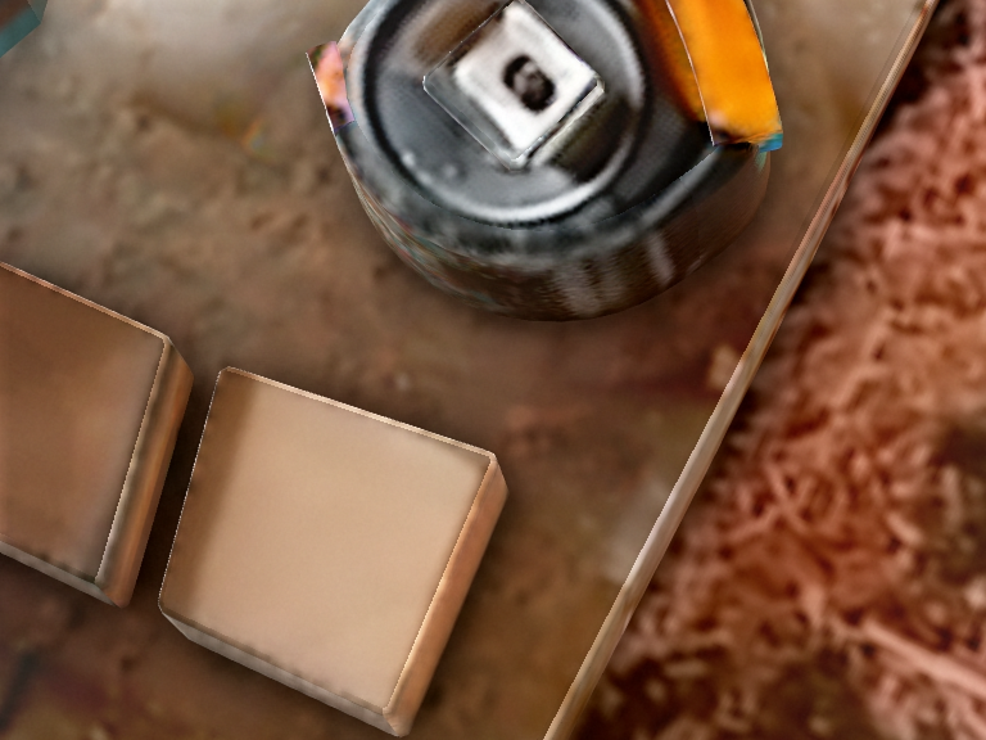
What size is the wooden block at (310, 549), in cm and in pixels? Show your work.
Real span ≈ 5.5 cm
Opposite edges: (183, 507), (465, 601)
Span in the image = √((465 − 183)² + (601 − 507)²) = 297 px
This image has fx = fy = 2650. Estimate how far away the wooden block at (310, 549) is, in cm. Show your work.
Distance from the camera = focal length × real span ÷ span in the image = 2650 × 5.5 ÷ 297 = 49.1 cm
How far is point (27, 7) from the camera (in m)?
0.51
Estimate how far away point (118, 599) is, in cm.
50.3
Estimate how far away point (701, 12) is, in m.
0.49
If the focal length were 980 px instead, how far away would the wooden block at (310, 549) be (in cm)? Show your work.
Distance from the camera = focal length × real span ÷ span in the image = 980 × 5.5 ÷ 297 = 18.1 cm
